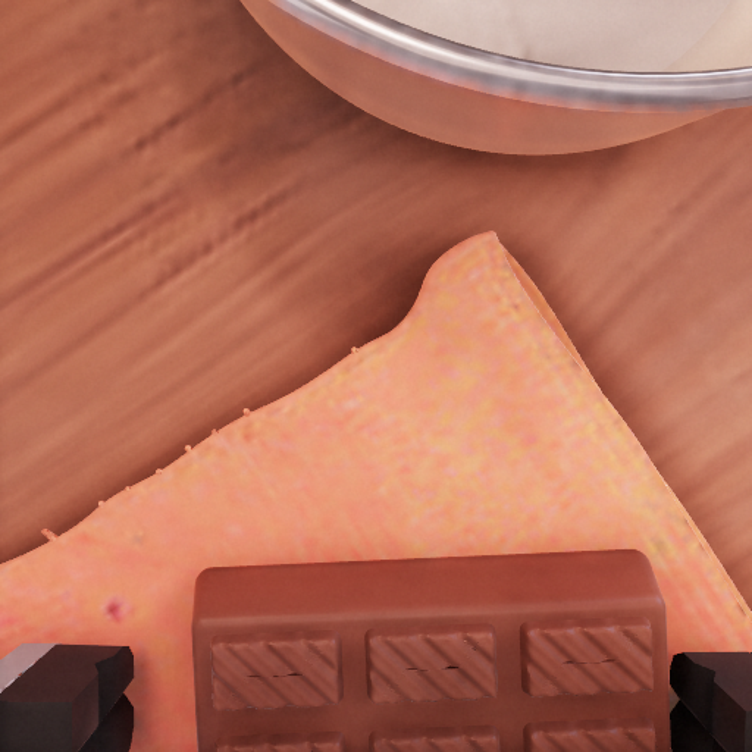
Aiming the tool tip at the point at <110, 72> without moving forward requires 5 cm left and 10 cm up.
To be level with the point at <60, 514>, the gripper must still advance 1 cm.
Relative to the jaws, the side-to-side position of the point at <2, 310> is 7 cm left.
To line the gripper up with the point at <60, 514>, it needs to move 6 cm left.
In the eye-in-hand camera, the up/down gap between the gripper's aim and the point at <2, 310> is 6 cm up.
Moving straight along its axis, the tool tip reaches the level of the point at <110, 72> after 1 cm.
